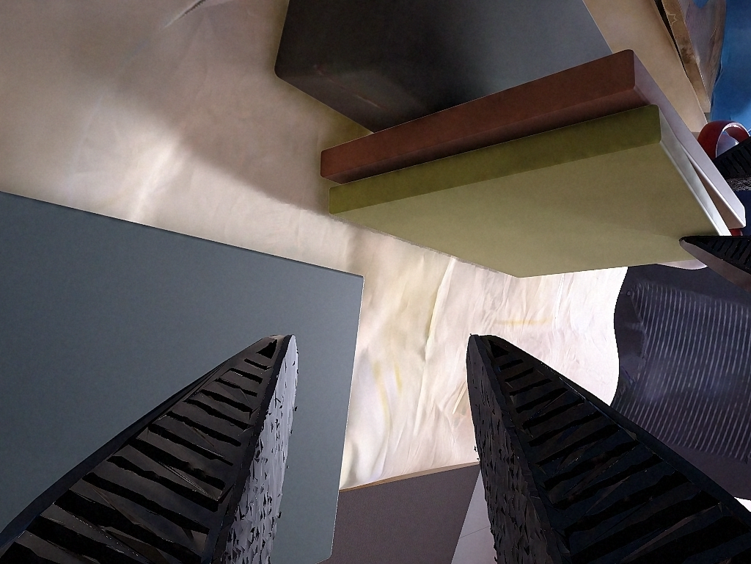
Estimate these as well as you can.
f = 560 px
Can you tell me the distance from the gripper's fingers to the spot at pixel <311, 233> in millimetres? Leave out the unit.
148

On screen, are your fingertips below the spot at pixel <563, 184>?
Yes.

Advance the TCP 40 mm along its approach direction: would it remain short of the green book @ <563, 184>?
Yes.

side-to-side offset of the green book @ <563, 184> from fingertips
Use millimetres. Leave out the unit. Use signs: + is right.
+66

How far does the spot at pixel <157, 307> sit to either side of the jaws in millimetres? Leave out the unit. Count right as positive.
-69

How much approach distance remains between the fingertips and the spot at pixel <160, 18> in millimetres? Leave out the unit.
104

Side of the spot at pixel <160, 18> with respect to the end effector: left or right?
left

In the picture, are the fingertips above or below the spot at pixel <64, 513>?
Above.

